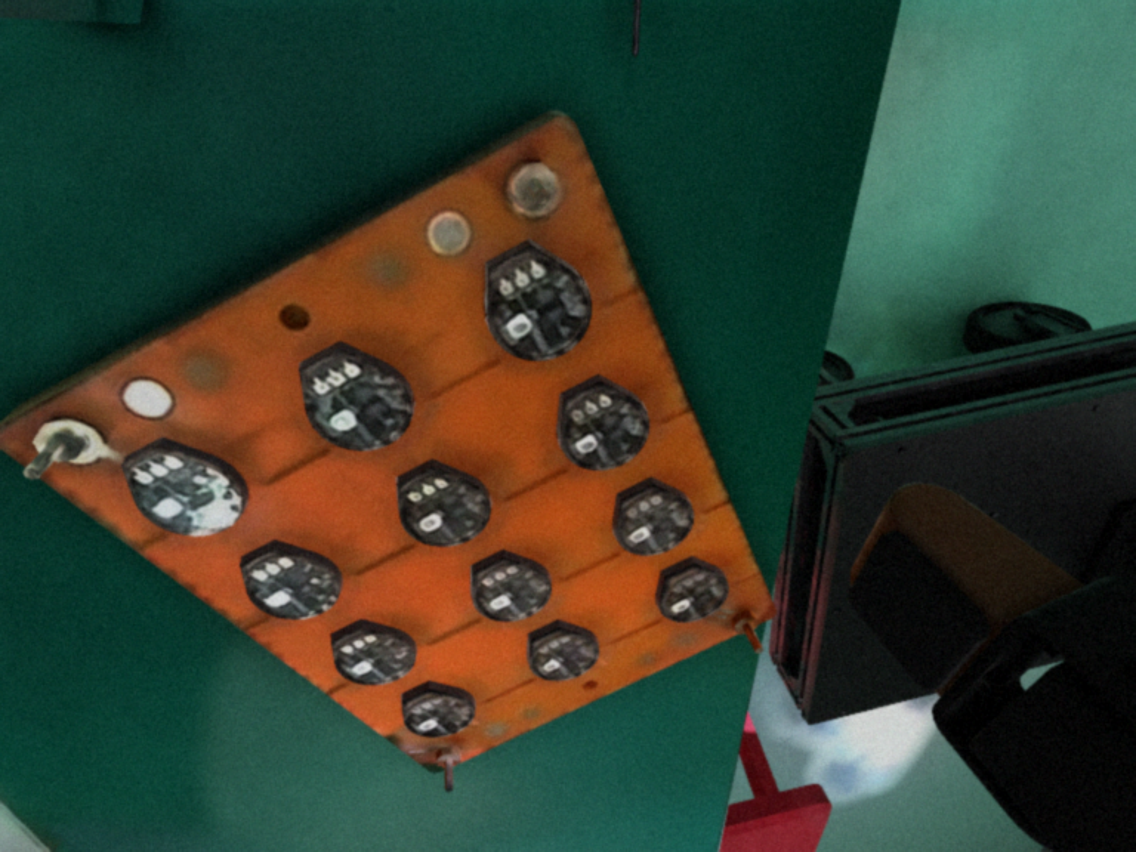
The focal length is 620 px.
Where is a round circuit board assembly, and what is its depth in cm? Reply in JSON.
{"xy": [570, 650], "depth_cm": 21.7}
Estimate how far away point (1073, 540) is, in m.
0.833
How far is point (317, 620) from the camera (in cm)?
19.1
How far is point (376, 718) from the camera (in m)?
0.221
